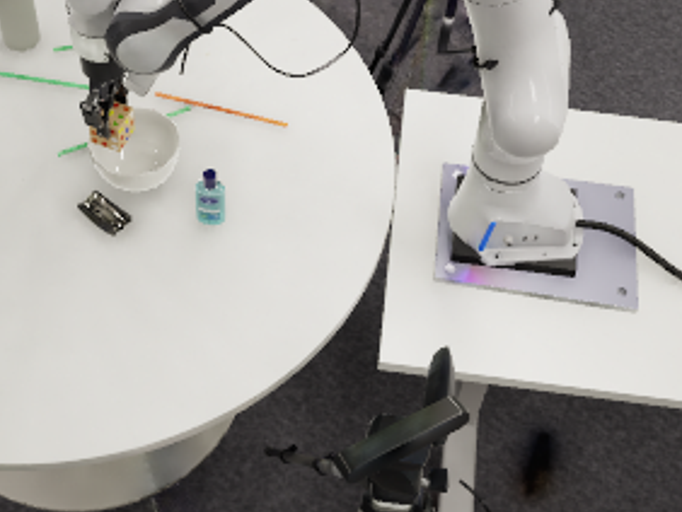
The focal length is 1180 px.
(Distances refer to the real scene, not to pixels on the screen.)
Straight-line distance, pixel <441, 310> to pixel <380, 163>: 31 centimeters.
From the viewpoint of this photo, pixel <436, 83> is 322 centimeters away.
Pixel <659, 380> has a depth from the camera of 186 centimeters.
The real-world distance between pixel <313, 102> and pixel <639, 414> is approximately 109 centimeters.
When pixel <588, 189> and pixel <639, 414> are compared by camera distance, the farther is pixel <639, 414>.
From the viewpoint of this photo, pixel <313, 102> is 215 centimeters away.
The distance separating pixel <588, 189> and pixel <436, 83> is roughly 122 centimeters.
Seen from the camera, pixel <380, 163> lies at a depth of 207 centimeters.
